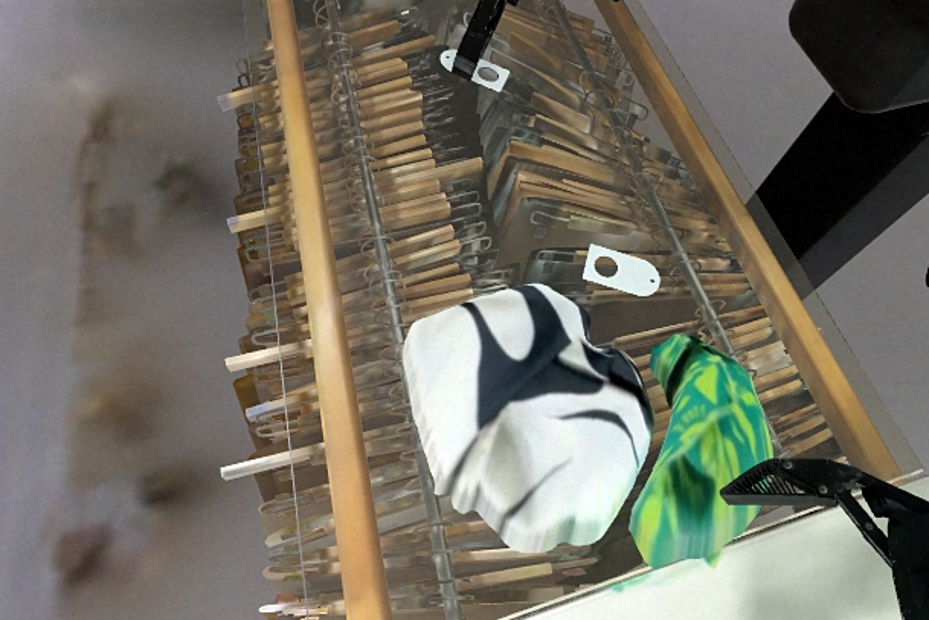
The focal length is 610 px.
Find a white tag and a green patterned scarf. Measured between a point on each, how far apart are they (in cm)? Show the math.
White tag: pixel (632, 283), depth ~ 70.3 cm
Green patterned scarf: pixel (676, 523), depth ~ 54.2 cm
Gap across the image ~ 19.8 cm
Depth gap = 70.3 - 54.2 = 16.1 cm
Total distance = sqrt(gap across the image**2 + depth gap**2) = sqrt(19.8**2 + 16.1**2) = 25.5 cm
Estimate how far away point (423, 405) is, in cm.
57.9
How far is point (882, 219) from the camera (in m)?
1.00
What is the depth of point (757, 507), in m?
0.58
